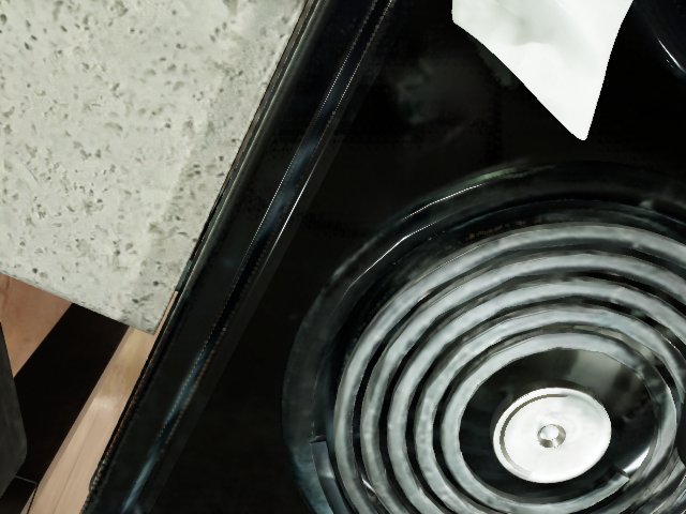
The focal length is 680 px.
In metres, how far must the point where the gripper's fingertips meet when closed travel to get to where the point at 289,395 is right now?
0.20

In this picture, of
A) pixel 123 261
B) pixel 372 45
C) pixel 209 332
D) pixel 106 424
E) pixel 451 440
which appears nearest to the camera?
pixel 372 45

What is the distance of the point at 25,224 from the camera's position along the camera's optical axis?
1.049 ft

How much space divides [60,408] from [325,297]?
0.55m

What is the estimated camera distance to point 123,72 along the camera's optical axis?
0.29 metres

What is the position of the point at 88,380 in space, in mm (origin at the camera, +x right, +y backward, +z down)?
(-289, -772, 141)

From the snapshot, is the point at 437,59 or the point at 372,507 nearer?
the point at 437,59

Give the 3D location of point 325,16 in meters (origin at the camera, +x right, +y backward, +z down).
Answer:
(-0.006, -0.225, -0.079)

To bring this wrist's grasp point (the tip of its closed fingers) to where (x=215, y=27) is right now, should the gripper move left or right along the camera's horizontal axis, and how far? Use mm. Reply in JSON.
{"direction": "left", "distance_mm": 54}

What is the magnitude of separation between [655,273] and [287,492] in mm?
188

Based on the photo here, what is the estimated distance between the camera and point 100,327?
2.850 ft

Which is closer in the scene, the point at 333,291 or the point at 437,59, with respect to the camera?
the point at 437,59

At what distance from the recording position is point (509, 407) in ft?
0.94

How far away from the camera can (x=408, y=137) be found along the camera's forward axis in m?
0.25

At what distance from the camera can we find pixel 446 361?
0.908 feet

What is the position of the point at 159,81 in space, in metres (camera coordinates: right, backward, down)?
(-0.079, -0.294, -0.076)

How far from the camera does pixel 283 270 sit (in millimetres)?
274

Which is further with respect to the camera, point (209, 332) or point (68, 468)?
point (68, 468)

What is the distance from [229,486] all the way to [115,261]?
0.393 feet

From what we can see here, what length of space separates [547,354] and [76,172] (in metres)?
0.24

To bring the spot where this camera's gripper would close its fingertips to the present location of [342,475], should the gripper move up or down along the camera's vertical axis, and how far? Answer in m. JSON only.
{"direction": "down", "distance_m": 0.086}

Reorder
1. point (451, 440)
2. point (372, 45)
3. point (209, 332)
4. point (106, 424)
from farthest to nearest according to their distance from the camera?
point (106, 424) > point (451, 440) > point (209, 332) > point (372, 45)

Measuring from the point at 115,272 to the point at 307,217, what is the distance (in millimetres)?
119

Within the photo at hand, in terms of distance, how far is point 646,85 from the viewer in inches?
9.67

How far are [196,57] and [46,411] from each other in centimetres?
54.0

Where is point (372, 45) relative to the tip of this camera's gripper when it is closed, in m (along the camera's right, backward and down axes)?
(0.009, -0.138, -0.086)

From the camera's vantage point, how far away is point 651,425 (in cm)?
33.7
